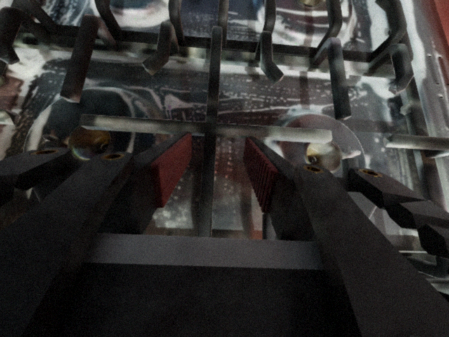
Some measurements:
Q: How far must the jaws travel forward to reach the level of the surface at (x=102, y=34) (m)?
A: 0.079 metres.
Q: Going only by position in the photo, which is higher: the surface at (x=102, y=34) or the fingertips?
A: The surface at (x=102, y=34).
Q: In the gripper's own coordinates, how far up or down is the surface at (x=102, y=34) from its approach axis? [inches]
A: 4.0 inches up.
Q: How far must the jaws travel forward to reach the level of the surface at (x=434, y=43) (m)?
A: 0.121 metres.
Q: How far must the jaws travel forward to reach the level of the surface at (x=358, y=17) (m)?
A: 0.174 metres.
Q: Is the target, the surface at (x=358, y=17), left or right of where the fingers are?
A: Right.
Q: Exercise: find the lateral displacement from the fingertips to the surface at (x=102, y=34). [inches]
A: 4.8 inches left.
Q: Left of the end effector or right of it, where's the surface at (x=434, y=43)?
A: Right.
